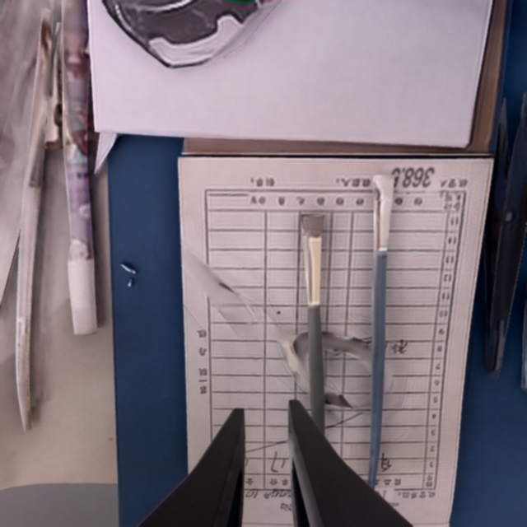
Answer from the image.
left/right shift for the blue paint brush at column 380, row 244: right by 1.8in
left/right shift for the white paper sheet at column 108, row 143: left by 2.5in
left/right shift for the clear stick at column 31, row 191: left by 3.8in
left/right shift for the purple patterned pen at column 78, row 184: left by 3.0in
